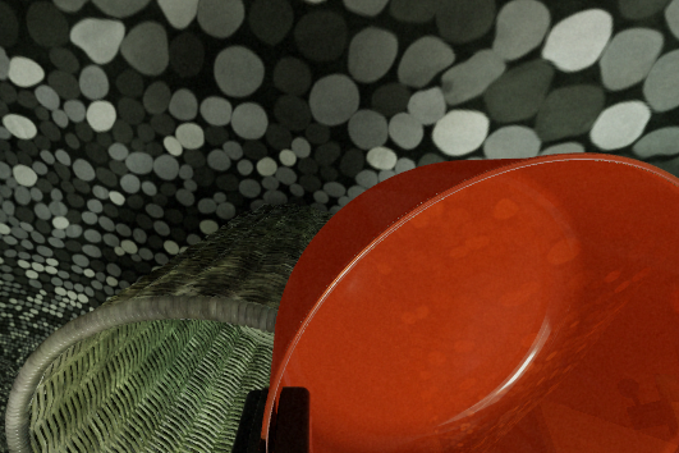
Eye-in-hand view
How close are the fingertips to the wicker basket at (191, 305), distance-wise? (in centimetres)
About 13.0 centimeters.

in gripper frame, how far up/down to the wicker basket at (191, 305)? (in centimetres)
Down 1.7 centimeters.

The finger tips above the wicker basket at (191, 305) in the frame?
No.

